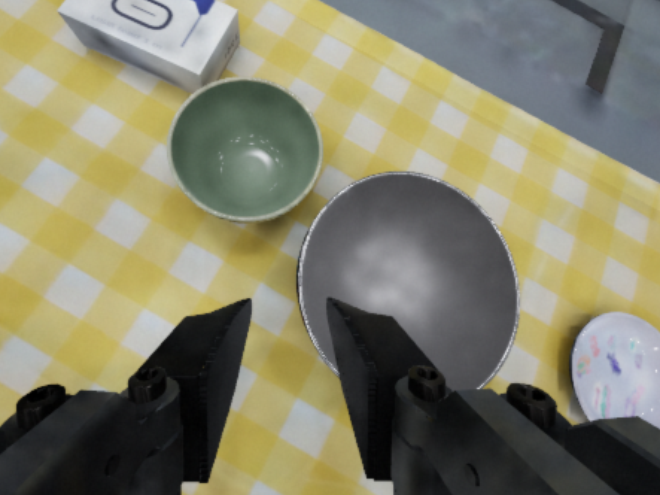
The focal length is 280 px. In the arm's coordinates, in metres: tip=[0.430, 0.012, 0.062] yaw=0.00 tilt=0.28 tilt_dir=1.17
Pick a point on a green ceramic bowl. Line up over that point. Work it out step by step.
Green ceramic bowl: pixel (233, 157)
Spot straight below the gripper: (275, 290)
Offset right in the image ≈ -0.033 m
Offset up in the image ≈ 0.100 m
Image right, in the arm's axes = (cos(yaw), sin(yaw)) = (cos(0.00), sin(0.00)) = (1.000, 0.000)
Image up, in the arm's axes = (-sin(yaw), cos(yaw)) = (0.000, 1.000)
Move = offset right * image right + offset up * image up = -0.033 * (1.000, 0.000) + 0.100 * (0.000, 1.000) = (-0.033, 0.100) m
Target = tip + move = (0.430, 0.012) + (-0.033, 0.100) = (0.397, 0.112) m
Length of the move = sqrt((-0.033)^2 + 0.100^2) = 0.105 m
Lined up before the move (within 0.02 m)? 0.105 >= 0.02, so no
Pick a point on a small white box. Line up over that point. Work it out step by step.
Small white box: pixel (163, 43)
Spot straight below the gripper: (275, 290)
Offset right in the image ≈ -0.083 m
Offset up in the image ≈ 0.172 m
Image right, in the arm's axes = (cos(yaw), sin(yaw)) = (cos(0.00), sin(0.00)) = (1.000, 0.000)
Image up, in the arm's axes = (-sin(yaw), cos(yaw)) = (0.000, 1.000)
Move = offset right * image right + offset up * image up = -0.083 * (1.000, 0.000) + 0.172 * (0.000, 1.000) = (-0.083, 0.172) m
Target = tip + move = (0.430, 0.012) + (-0.083, 0.172) = (0.347, 0.184) m
Length of the move = sqrt((-0.083)^2 + 0.172^2) = 0.191 m
Lined up before the move (within 0.02 m)? 0.191 >= 0.02, so no
